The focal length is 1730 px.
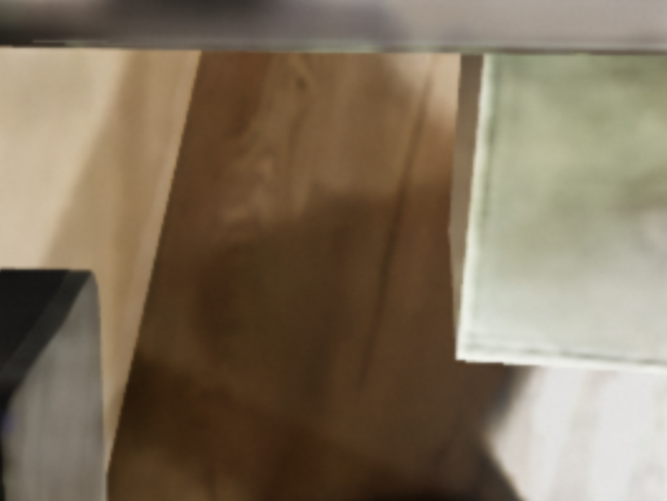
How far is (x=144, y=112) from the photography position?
1.011 meters

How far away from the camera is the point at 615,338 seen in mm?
171

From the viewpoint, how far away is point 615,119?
0.509 feet

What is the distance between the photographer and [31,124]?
29.04 inches

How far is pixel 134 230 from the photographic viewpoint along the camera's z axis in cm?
107.9

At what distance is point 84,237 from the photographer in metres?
0.919

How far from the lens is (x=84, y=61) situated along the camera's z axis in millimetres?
812

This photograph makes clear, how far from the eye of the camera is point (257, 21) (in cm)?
12.4

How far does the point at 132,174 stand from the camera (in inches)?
40.18

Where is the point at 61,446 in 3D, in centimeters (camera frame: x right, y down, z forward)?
(-1.8, 1.3, 11.4)
